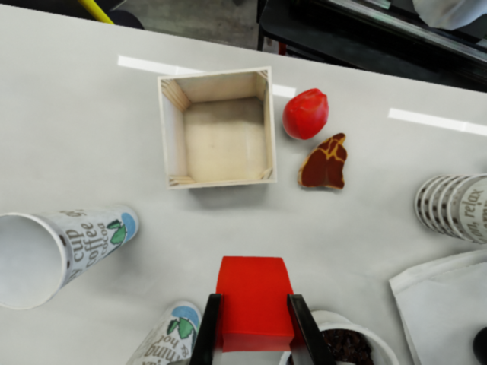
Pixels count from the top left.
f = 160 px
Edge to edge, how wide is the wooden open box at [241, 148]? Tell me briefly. 0.132 metres wide.
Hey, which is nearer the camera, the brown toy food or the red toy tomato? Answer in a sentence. The nearer one is the red toy tomato.
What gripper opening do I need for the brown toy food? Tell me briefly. About 0.057 metres across.
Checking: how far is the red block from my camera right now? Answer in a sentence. The depth is 0.069 metres.
